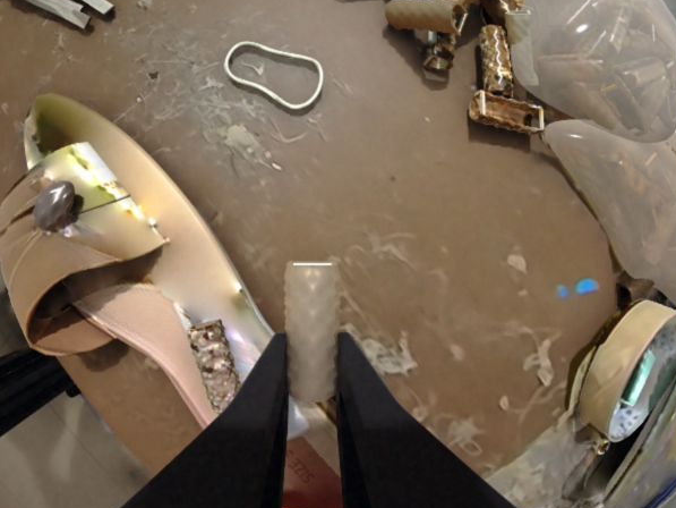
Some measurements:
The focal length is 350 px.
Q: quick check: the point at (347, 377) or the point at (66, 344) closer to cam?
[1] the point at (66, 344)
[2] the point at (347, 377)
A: [2]
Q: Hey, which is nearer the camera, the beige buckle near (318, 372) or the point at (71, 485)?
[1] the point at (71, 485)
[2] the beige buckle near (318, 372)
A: [2]
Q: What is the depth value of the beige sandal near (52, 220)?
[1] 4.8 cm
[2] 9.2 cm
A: [2]
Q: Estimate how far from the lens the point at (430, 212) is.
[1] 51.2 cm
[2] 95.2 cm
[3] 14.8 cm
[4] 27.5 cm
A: [3]
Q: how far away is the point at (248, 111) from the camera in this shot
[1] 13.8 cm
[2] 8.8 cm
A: [1]
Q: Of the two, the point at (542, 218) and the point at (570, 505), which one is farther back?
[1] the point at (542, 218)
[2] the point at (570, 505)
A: [2]
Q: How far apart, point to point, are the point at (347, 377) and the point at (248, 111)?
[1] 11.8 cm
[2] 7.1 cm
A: [1]
